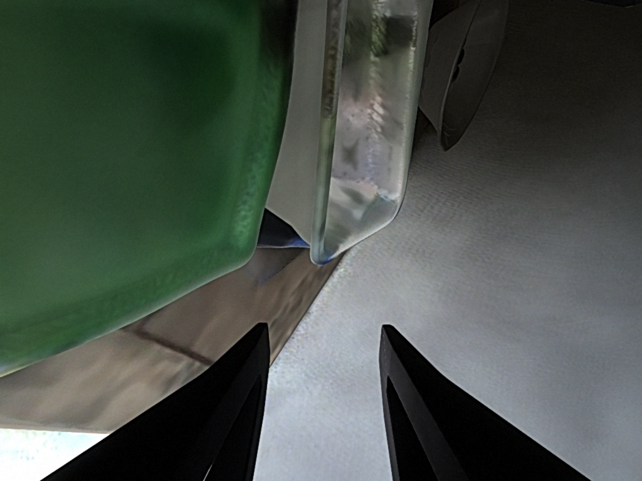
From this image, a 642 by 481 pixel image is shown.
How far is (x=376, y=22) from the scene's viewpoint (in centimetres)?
27.6

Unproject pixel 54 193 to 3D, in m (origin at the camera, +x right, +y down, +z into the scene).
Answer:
(-0.076, -0.013, 0.106)

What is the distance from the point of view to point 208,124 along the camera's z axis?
0.138 metres

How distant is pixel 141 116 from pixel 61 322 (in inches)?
2.81

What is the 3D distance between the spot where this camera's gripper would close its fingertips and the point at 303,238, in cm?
15.9

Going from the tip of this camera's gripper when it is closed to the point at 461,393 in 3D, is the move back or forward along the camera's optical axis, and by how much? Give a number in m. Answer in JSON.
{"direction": "back", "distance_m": 0.044}

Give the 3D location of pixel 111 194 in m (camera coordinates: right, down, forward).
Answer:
(-0.068, -0.015, 0.119)

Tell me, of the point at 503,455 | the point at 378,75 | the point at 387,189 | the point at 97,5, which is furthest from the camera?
the point at 387,189

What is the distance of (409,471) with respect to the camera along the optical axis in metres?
0.088

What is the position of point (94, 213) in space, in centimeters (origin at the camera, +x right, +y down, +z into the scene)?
(-7.2, -0.9, 11.7)

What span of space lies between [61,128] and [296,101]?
13.2 centimetres

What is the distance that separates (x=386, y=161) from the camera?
333 mm

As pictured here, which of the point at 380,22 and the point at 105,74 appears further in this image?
the point at 380,22

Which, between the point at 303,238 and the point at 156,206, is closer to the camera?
the point at 156,206

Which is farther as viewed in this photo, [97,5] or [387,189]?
[387,189]

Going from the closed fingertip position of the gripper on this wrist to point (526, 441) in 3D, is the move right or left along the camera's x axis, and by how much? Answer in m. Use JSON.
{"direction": "right", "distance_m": 0.030}

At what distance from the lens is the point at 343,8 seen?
16.2cm

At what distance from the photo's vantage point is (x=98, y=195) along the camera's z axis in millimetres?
116

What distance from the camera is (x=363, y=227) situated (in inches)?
12.41

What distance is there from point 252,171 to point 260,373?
3.63 inches

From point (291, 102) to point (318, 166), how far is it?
4.1cm

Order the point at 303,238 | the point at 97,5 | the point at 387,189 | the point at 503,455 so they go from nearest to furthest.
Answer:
1. the point at 503,455
2. the point at 97,5
3. the point at 303,238
4. the point at 387,189

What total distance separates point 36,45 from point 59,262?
0.061 meters

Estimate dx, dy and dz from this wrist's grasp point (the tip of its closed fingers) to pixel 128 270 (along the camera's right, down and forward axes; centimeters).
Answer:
(-7.2, -1.9, 2.3)

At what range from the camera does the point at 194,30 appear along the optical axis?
0.390ft

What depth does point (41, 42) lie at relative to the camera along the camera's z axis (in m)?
0.088

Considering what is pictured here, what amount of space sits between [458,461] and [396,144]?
296mm
